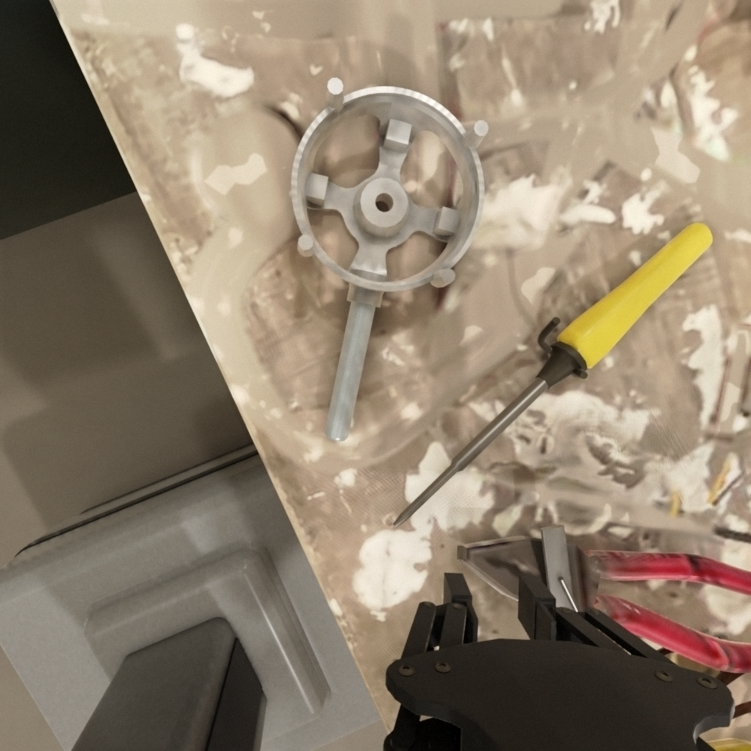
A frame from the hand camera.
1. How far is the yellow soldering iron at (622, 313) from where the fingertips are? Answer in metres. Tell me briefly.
Around 0.148 metres, I'd say.
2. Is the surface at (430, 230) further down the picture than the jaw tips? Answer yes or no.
No.
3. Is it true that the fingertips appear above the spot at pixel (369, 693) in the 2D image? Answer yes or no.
Yes.
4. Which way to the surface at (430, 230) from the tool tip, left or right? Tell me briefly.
Easy: left.
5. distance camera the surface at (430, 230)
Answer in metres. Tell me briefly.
Depth: 0.220 metres.
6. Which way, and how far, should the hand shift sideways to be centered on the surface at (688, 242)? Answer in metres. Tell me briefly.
Close to 0.110 metres right.
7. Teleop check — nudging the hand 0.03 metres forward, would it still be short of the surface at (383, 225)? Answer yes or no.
no
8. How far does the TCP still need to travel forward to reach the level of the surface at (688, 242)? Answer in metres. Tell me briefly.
About 0.039 metres along the axis.
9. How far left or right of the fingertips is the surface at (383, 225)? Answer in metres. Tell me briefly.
Roughly 0.045 metres left.
